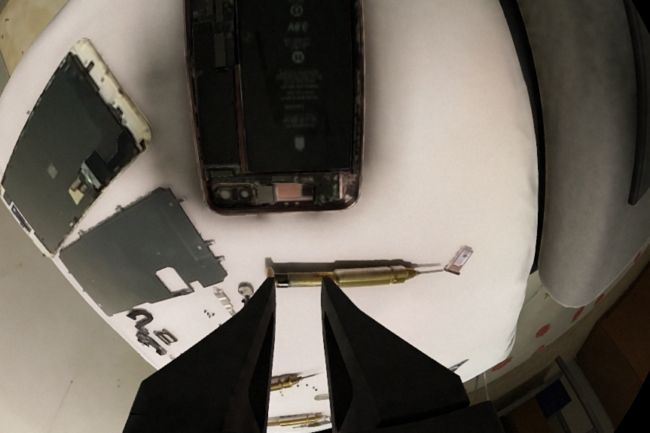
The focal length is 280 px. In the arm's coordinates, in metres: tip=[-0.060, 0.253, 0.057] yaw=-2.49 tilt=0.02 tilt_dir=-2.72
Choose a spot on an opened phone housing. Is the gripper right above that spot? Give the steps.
Opened phone housing: at (289, 27)
Where the gripper would land: (295, 238)
Error right in the picture ≈ -0.001 m
Error up in the picture ≈ 0.105 m
Picture right, in the arm's axes = (cos(yaw), sin(yaw)) = (cos(-2.49), sin(-2.49)) = (-0.795, -0.606)
Picture up, in the arm's axes = (-sin(yaw), cos(yaw)) = (0.606, -0.795)
Move = error right · picture right + error up · picture up = -0.001 · (-0.795, -0.606) + 0.105 · (0.606, -0.795) = (0.064, -0.083) m
Target = tip + move = (-0.060, 0.253) + (0.064, -0.083) = (0.004, 0.170) m
Length of the move = √(0.064² + (-0.083)²) = 0.105 m
Lined up (within 0.02 m)? 0.105 ≥ 0.02, so no
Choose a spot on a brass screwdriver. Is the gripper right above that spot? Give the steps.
Brass screwdriver: at (407, 273)
Where the gripper would land: (295, 238)
Error right in the picture ≈ 0.068 m
Error up in the picture ≈ -0.024 m
Picture right, in the arm's axes = (cos(yaw), sin(yaw)) = (cos(-2.49), sin(-2.49)) = (-0.795, -0.606)
Picture up, in the arm's axes = (-sin(yaw), cos(yaw)) = (0.606, -0.795)
Move = error right · picture right + error up · picture up = 0.068 · (-0.795, -0.606) + (-0.024) · (0.606, -0.795) = (-0.069, -0.022) m
Target = tip + move = (-0.060, 0.253) + (-0.069, -0.022) = (-0.129, 0.231) m
Length of the move = √((-0.069)² + (-0.022)²) = 0.072 m
Lined up (within 0.02 m)? 0.072 ≥ 0.02, so no
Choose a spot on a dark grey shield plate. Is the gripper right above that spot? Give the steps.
Dark grey shield plate: at (141, 237)
Where the gripper would land: (295, 238)
Error right in the picture ≈ -0.093 m
Error up in the picture ≈ 0.000 m
Picture right, in the arm's axes = (cos(yaw), sin(yaw)) = (cos(-2.49), sin(-2.49)) = (-0.795, -0.606)
Picture up, in the arm's axes = (-sin(yaw), cos(yaw)) = (0.606, -0.795)
Move = error right · picture right + error up · picture up = -0.093 · (-0.795, -0.606) + 0.000 · (0.606, -0.795) = (0.074, 0.056) m
Target = tip + move = (-0.060, 0.253) + (0.074, 0.056) = (0.014, 0.309) m
Length of the move = √(0.074² + 0.056²) = 0.093 m
Lined up (within 0.02 m)? 0.093 ≥ 0.02, so no
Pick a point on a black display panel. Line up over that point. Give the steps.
Black display panel: at (77, 163)
Where the gripper would land: (295, 238)
Error right in the picture ≈ -0.126 m
Error up in the picture ≈ 0.051 m
Picture right, in the arm's axes = (cos(yaw), sin(yaw)) = (cos(-2.49), sin(-2.49)) = (-0.795, -0.606)
Picture up, in the arm's axes = (-sin(yaw), cos(yaw)) = (0.606, -0.795)
Move = error right · picture right + error up · picture up = -0.126 · (-0.795, -0.606) + 0.051 · (0.606, -0.795) = (0.131, 0.036) m
Target = tip + move = (-0.060, 0.253) + (0.131, 0.036) = (0.071, 0.289) m
Length of the move = √(0.131² + 0.036²) = 0.136 m
Already lined up (within 0.02 m)? 0.136 ≥ 0.02, so no
